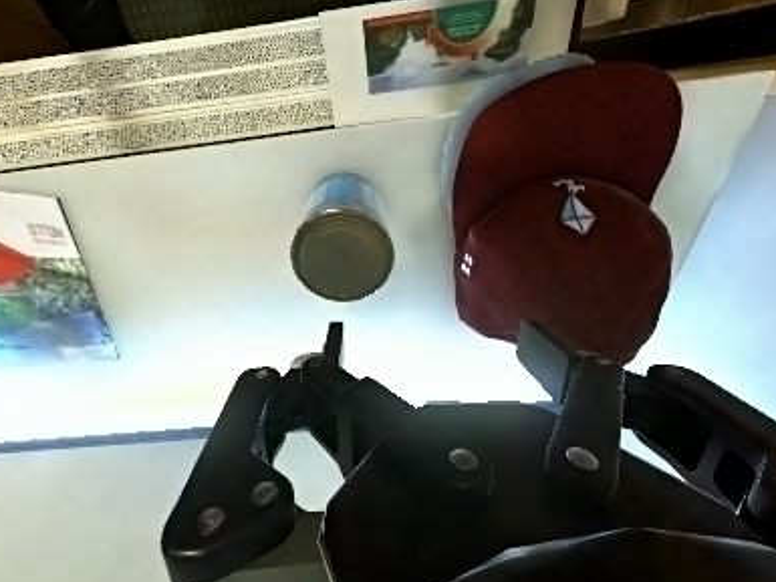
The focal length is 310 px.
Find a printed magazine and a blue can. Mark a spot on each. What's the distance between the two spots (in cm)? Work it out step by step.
Printed magazine: pixel (27, 266), depth ≈ 34.1 cm
Blue can: pixel (345, 214), depth ≈ 20.3 cm
Difference in the image plane ≈ 35.9 cm
Depth difference = 34.1 - 20.3 = 13.8 cm
Distance = √(difference in the image plane² + depth difference²) = √(35.9² + 13.8²) = 38.5 cm
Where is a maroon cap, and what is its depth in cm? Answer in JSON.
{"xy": [571, 254], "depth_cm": 23.4}
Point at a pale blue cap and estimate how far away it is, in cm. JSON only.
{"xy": [521, 73], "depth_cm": 23.7}
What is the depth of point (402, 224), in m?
0.328
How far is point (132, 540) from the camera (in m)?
0.340
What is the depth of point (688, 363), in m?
0.369
